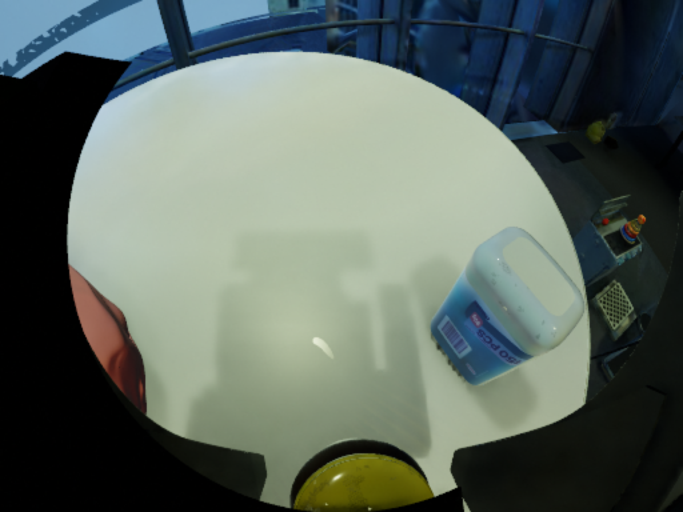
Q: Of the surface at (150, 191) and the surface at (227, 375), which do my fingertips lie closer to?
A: surface at (227, 375)
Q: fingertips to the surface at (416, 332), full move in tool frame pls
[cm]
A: 4.5 to the right / 2.1 up / 10.7 forward
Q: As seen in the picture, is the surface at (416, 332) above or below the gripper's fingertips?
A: above
